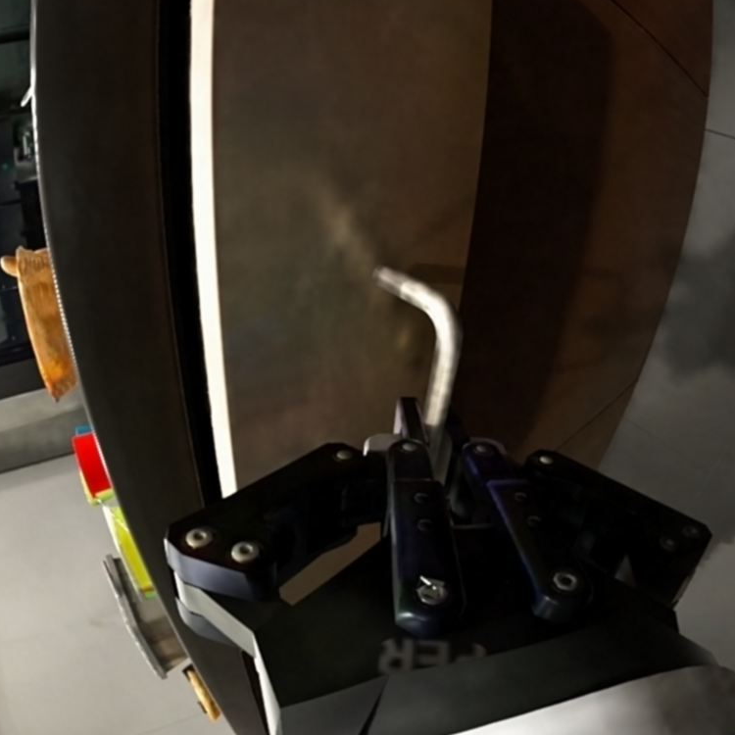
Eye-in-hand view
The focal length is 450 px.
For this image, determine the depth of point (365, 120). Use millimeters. Around 121 mm.
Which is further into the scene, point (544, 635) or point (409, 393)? I think point (409, 393).
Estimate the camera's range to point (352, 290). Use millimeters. Depth: 150 mm.
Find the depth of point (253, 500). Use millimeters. 96 mm from the camera.
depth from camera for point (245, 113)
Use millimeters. I'd say 99 mm.
